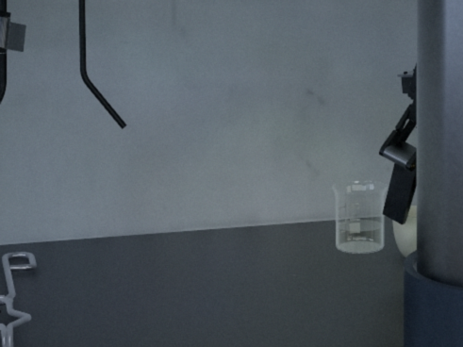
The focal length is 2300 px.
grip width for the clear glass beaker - 0.05 metres
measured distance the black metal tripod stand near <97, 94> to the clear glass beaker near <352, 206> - 0.26 metres
